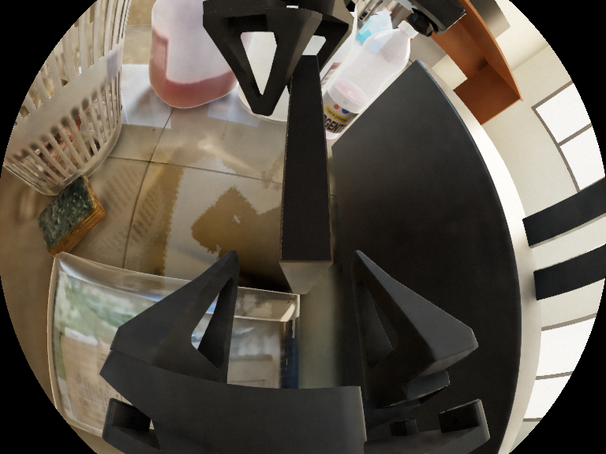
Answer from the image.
[INFO] the white plastic wastebasket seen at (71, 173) along-axis offset from the gripper tips: 10.8 cm
[INFO] remaining TCP advance to the translucent bottle seen at (389, 45): 23.8 cm
[INFO] fingertip distance (the surface at (258, 106)): 10.3 cm
[INFO] depth at the surface at (428, 156): 17.2 cm
